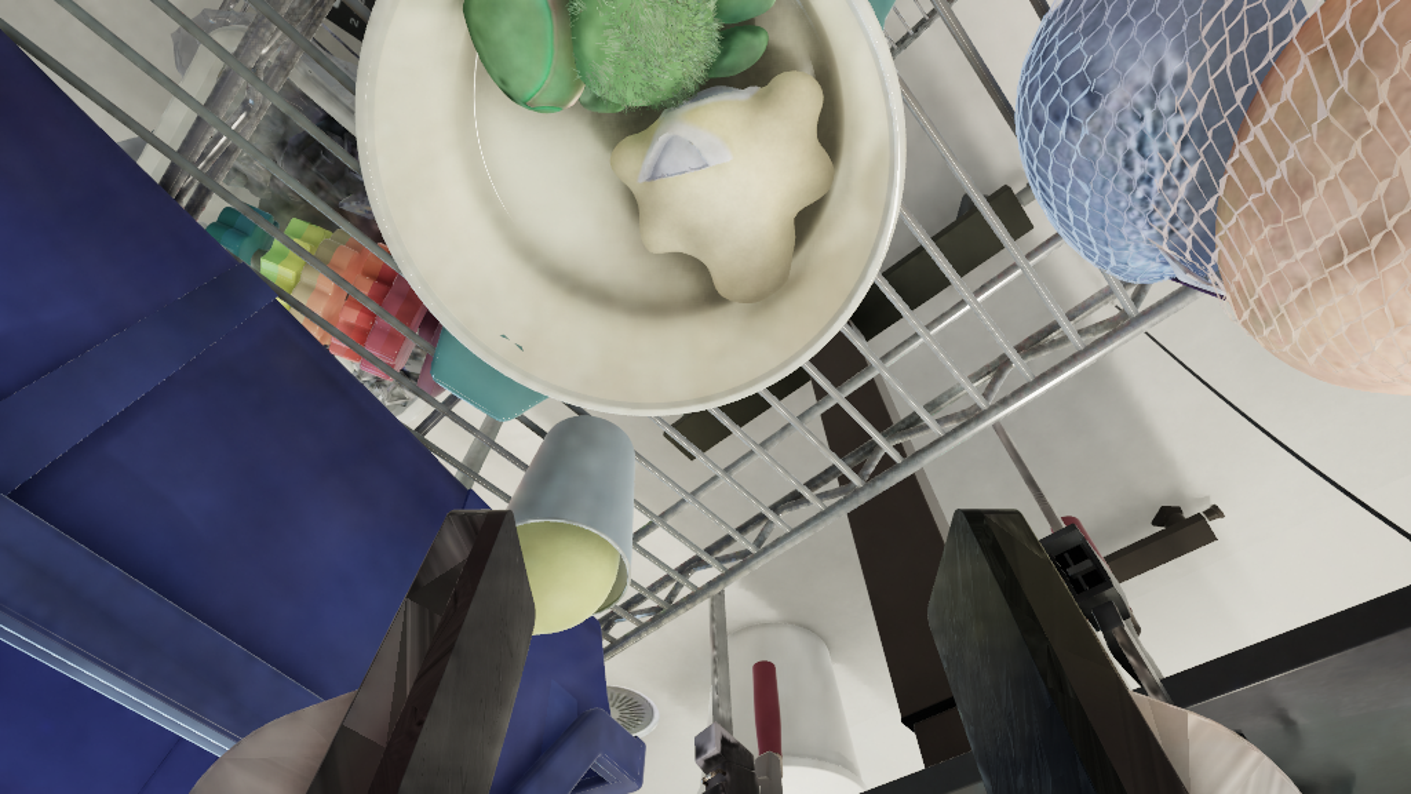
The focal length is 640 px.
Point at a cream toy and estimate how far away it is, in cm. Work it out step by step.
Pixel: (699, 152)
Endpoints: (640, 233), (828, 155)
Size in the image = √((828 - 640)² + (233 - 155)²) = 204 px
True size ≈ 5.9 cm
Depth = focal length × true size / size in the image = 640 × 5.9 / 204 = 18.5 cm
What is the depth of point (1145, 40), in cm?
13.9
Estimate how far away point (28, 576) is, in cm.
12.3
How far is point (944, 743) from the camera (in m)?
0.447
